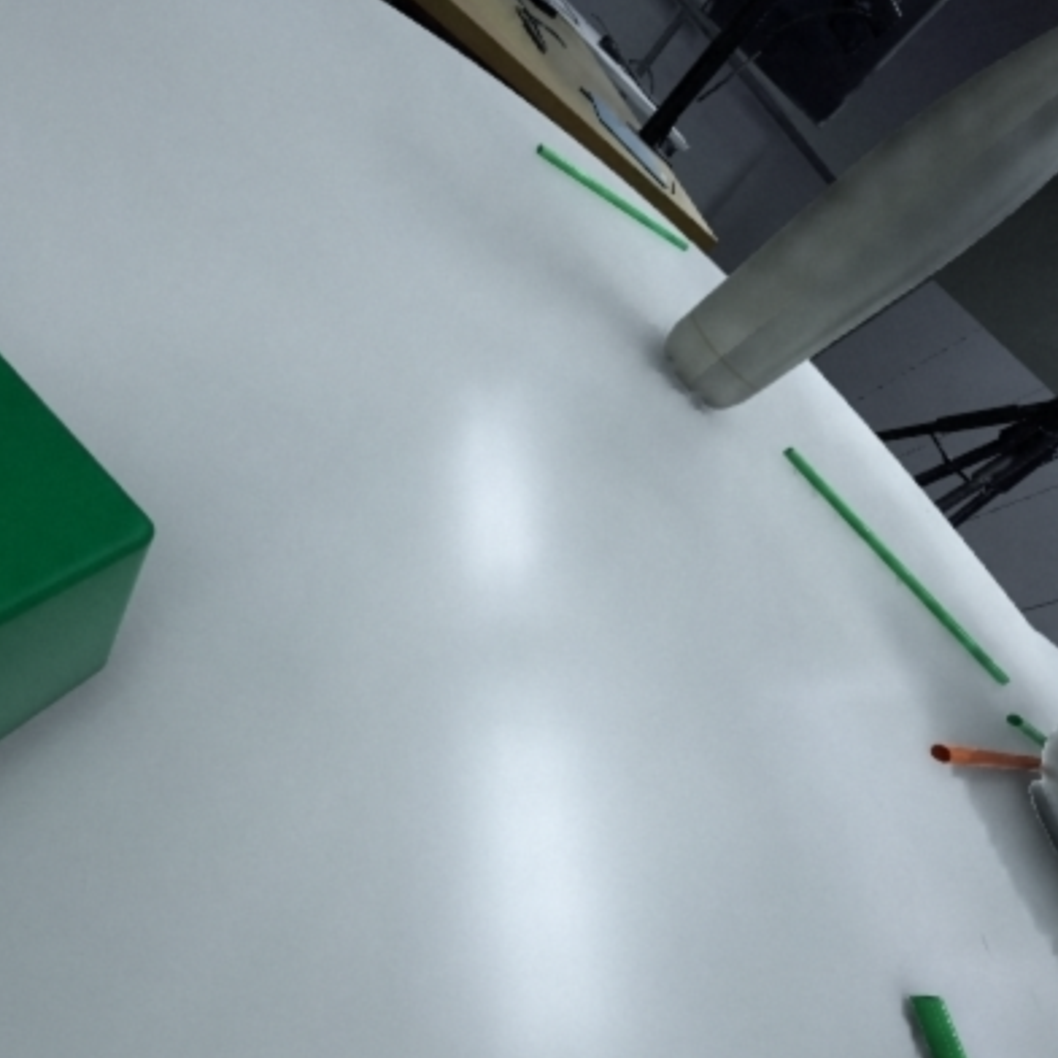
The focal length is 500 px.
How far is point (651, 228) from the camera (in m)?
0.532
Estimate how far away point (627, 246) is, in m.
0.435
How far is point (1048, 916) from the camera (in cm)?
22.9
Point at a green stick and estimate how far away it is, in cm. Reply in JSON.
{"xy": [929, 1016], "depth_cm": 14.1}
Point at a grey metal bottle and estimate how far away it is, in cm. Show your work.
Position in the image: (862, 236)
Edges: (895, 132), (976, 240)
Apparent span = sqrt((976 - 895)^2 + (240 - 132)^2) = 135 px
Real span ≈ 6.4 cm
Depth = focal length * real span / apparent span = 500 * 6.4 / 135 = 23.7 cm
